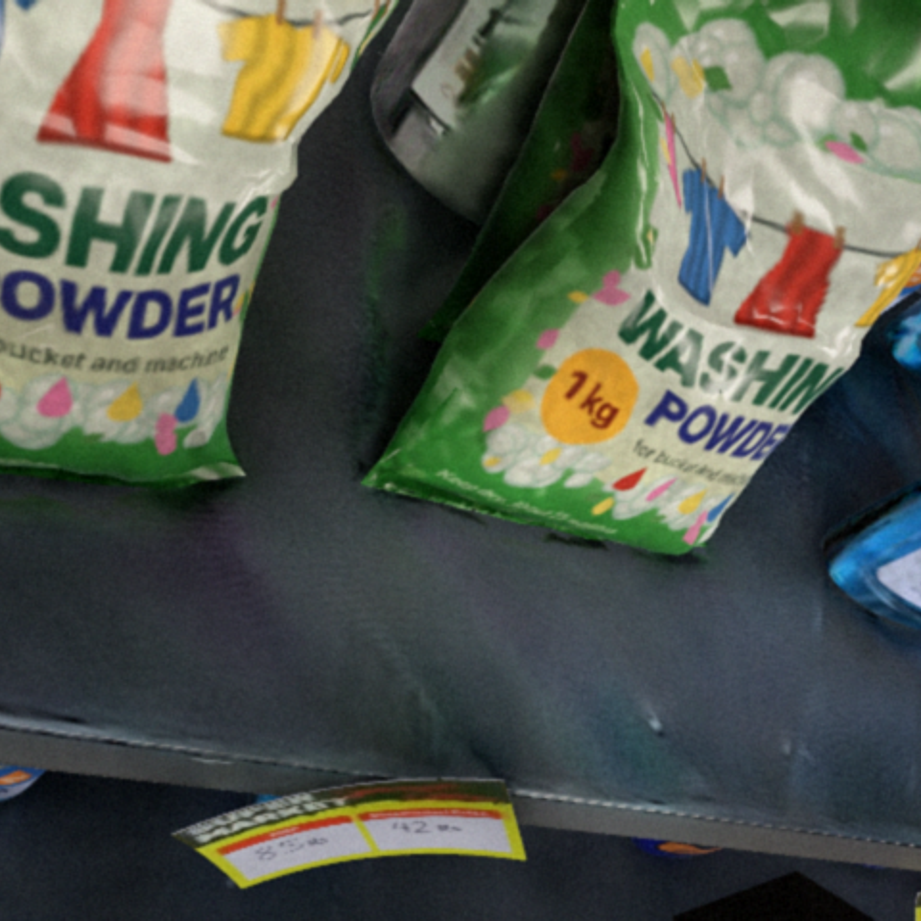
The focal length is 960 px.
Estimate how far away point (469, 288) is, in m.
0.38
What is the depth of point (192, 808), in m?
0.66
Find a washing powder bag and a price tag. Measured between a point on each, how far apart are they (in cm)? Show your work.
Washing powder bag: at (749, 269), depth ≈ 30.9 cm
Price tag: at (330, 820), depth ≈ 31.7 cm
Difference in the image plane ≈ 22.5 cm
Depth difference = 31.7 - 30.9 = 0.8 cm
Total distance = sqrt(difference in the image plane^2 + depth difference^2) = sqrt(22.5^2 + 0.8^2) = 22.5 cm
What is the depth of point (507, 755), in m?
0.32
